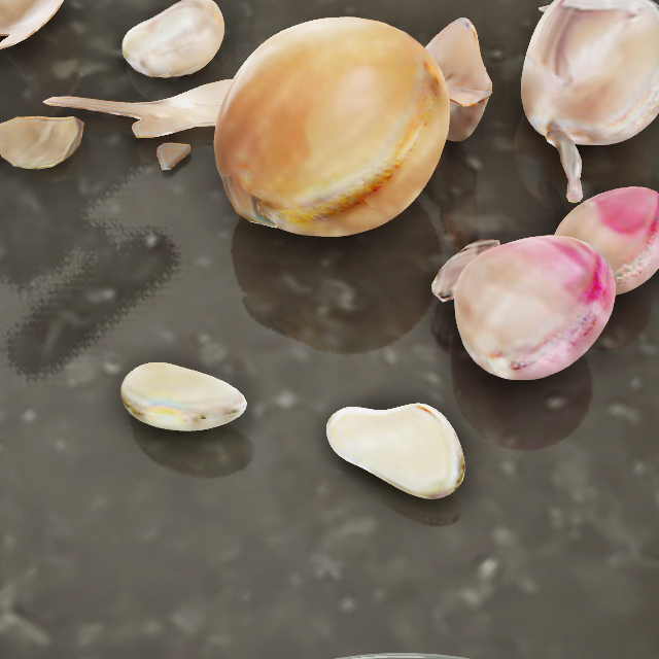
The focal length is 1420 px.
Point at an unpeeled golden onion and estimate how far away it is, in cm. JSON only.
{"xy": [347, 104], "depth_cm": 32.4}
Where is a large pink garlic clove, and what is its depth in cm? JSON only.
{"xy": [550, 288], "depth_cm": 31.7}
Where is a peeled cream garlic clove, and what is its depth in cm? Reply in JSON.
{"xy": [419, 449], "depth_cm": 31.5}
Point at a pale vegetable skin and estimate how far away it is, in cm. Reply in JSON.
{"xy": [165, 119], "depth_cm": 38.5}
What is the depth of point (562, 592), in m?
0.312
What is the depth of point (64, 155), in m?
0.379
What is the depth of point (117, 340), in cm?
35.2
